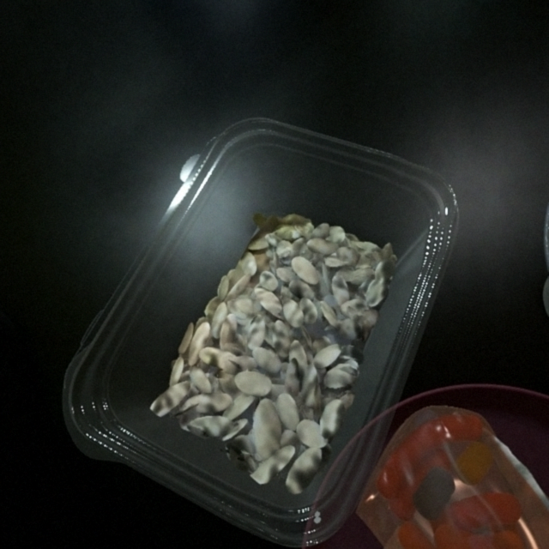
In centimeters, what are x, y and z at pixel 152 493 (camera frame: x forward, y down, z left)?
(23.5, 12.1, 6.7)

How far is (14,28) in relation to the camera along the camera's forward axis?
0.383 m

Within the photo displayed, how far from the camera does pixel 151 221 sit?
29.7 centimetres

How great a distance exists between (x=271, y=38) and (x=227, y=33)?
3.8 centimetres

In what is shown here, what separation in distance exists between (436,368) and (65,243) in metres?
0.256

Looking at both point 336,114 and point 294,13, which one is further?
point 294,13

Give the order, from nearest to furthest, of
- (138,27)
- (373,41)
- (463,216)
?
1. (463,216)
2. (373,41)
3. (138,27)

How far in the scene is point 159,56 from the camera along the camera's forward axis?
1.157 ft

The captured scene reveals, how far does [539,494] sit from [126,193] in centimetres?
29.7

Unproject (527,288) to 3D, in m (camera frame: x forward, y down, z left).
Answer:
(0.254, 0.008, -0.151)

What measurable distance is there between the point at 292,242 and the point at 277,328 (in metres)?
0.069

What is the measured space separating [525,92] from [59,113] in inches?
13.88

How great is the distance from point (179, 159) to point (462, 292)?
214 millimetres

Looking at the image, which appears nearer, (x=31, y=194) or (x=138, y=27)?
(x=31, y=194)

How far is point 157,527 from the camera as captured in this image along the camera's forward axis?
0.751ft

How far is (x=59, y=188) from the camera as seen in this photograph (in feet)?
1.034

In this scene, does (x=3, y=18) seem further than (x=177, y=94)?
Yes

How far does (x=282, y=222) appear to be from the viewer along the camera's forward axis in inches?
11.02

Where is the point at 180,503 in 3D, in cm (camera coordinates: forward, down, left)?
(23.2, 12.5, 5.1)

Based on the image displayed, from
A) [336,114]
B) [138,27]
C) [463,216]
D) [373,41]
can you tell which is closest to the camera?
[463,216]

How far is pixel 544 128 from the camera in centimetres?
29.1

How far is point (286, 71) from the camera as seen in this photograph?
1.091 ft

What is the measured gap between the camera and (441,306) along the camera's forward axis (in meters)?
0.255
